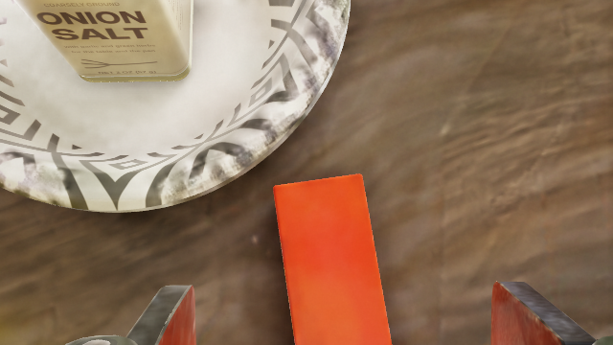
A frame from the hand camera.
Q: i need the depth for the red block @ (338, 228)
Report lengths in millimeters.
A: around 209 mm
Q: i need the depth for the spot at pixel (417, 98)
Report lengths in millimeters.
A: around 251 mm
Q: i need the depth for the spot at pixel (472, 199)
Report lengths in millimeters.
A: around 241 mm
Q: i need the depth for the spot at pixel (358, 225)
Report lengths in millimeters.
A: around 209 mm
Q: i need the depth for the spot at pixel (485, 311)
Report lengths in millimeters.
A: around 232 mm
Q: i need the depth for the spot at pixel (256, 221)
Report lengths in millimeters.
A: around 239 mm
